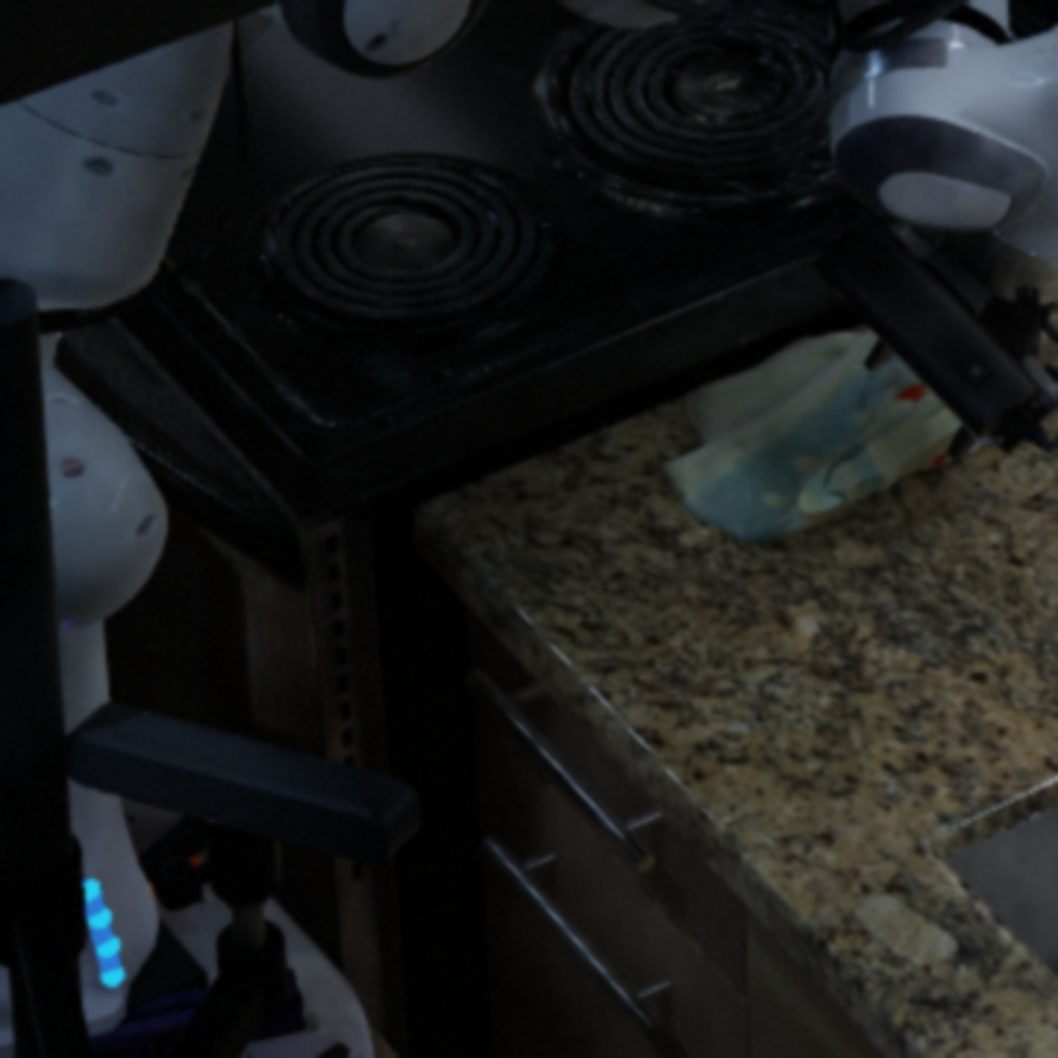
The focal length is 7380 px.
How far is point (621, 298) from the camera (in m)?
4.26
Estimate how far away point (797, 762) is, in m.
4.03
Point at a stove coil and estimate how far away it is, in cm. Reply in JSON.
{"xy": [418, 254], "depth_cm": 427.8}
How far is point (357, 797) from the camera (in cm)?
339.9
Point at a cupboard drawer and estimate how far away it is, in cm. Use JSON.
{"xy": [580, 950], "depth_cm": 422.3}
